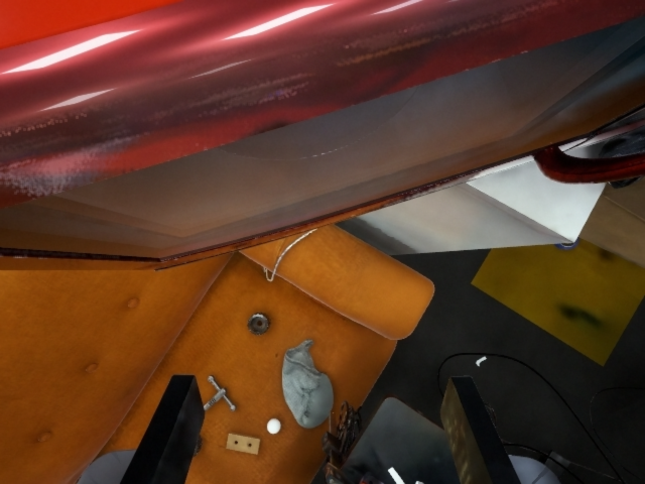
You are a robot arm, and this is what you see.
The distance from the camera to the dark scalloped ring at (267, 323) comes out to 934 millimeters.
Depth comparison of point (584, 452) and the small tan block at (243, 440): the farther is point (584, 452).
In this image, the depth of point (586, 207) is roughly 341 millimeters.
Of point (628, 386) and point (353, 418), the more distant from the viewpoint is point (628, 386).
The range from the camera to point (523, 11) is 69 millimeters.
